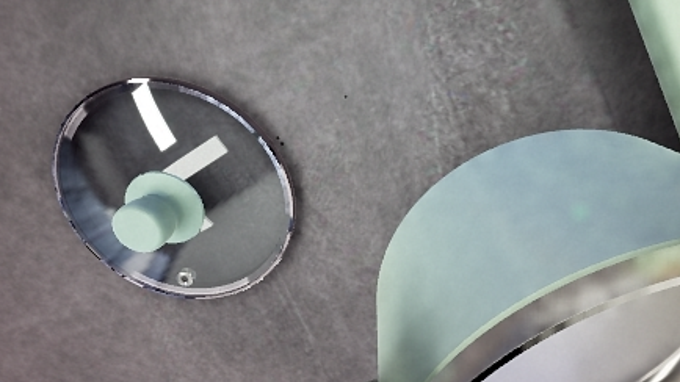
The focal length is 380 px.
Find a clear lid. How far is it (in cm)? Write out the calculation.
Location: (152, 165)
Edges: (83, 97), (263, 277)
Size in the image = sqrt((263 - 83)^2 + (277 - 97)^2) = 255 px
Real size: about 15.6 cm
Depth = focal length * real size / size in the image = 380 * 15.6 / 255 = 23.2 cm
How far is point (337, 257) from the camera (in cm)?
27.0
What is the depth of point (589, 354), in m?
0.182
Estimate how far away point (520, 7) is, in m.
0.206
